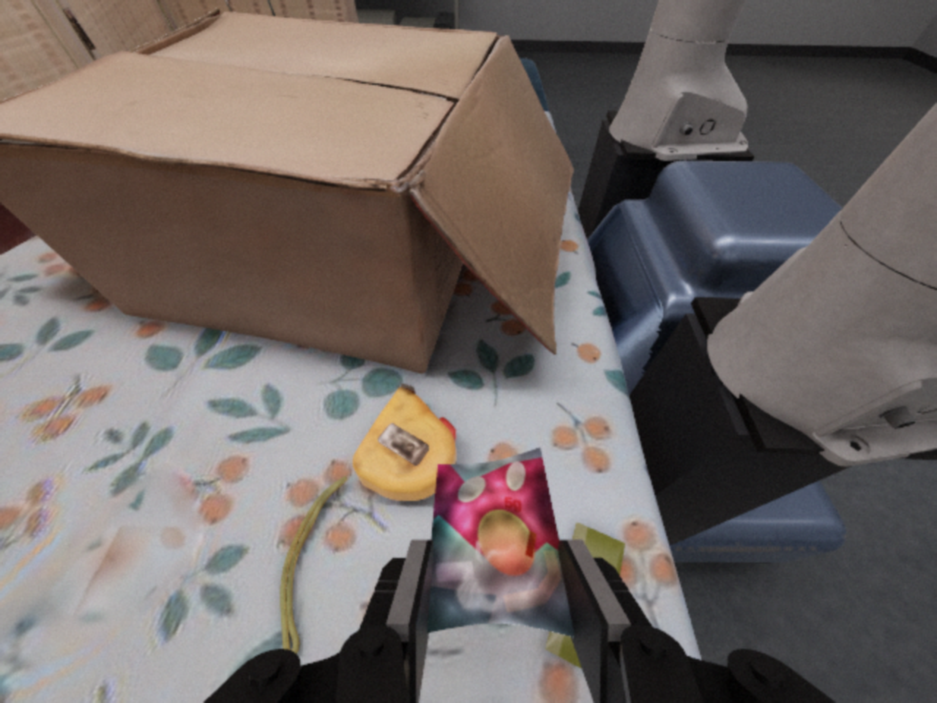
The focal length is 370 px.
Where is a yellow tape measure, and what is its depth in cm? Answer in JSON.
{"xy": [396, 441], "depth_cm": 26.5}
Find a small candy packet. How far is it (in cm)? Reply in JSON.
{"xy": [486, 507], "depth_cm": 12.5}
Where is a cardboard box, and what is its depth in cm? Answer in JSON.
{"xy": [283, 237], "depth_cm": 25.0}
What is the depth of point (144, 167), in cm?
22.8
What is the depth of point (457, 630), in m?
0.229
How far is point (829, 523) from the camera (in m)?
0.686
